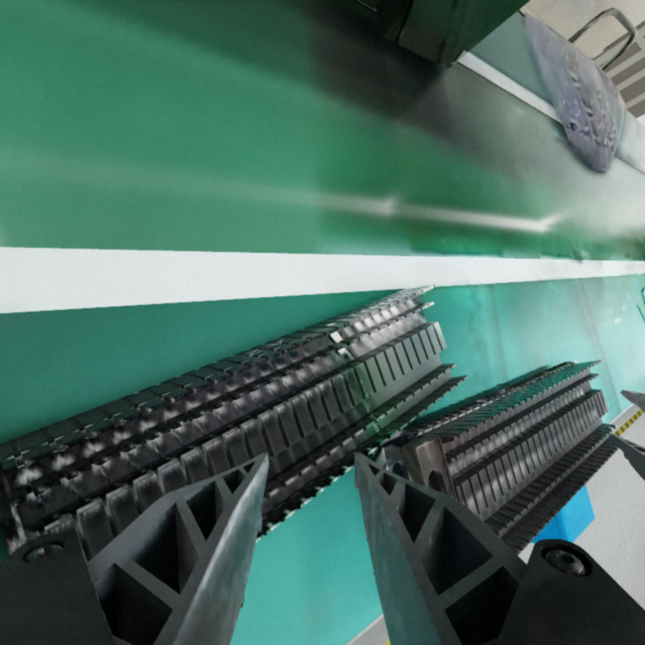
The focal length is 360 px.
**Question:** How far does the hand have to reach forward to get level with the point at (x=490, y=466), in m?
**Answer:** About 0.235 metres.

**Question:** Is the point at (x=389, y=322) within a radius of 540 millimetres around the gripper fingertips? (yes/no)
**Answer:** Yes

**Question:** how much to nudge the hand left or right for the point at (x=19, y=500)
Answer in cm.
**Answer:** Just about 15.0 centimetres to the left.

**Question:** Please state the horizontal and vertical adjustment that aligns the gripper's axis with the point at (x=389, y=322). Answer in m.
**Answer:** To line the gripper up with the point at (x=389, y=322) in its own frame, it should move 0.079 metres to the right and 0.020 metres up.

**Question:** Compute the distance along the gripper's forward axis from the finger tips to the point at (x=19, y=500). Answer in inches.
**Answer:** Approx. 2.7 inches.

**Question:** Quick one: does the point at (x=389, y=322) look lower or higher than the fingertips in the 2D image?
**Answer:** The point at (x=389, y=322) is higher in the 2D image.

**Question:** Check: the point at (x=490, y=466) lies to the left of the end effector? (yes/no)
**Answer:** No

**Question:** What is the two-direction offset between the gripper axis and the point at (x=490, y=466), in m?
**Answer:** It's 0.177 metres to the right and 0.121 metres down.

